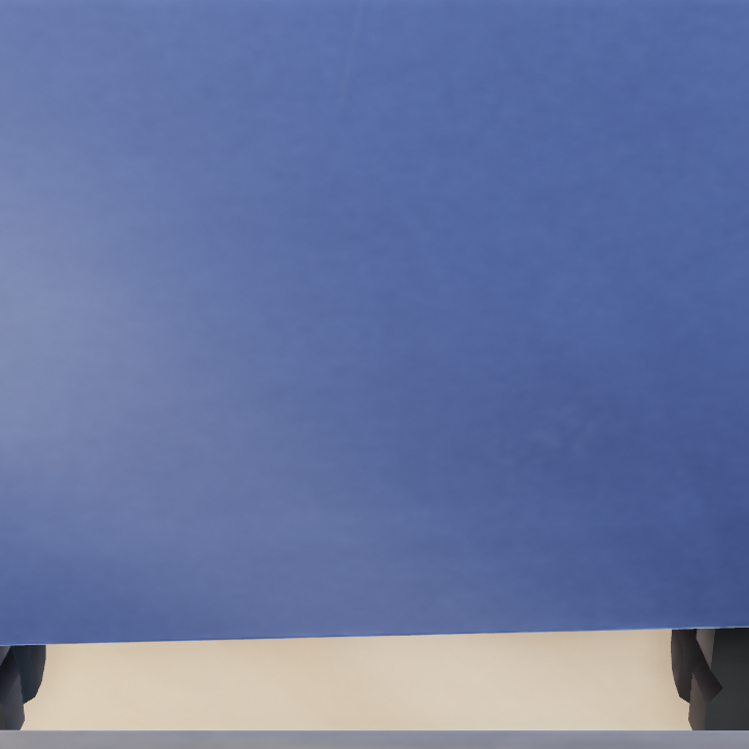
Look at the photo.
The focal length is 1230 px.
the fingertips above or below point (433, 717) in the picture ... Above
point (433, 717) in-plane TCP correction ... Right by 10 mm, then down by 27 mm
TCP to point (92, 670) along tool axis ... 14 mm
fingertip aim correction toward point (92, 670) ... Left by 38 mm, then down by 19 mm
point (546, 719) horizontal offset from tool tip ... Right by 26 mm
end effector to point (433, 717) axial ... 14 mm
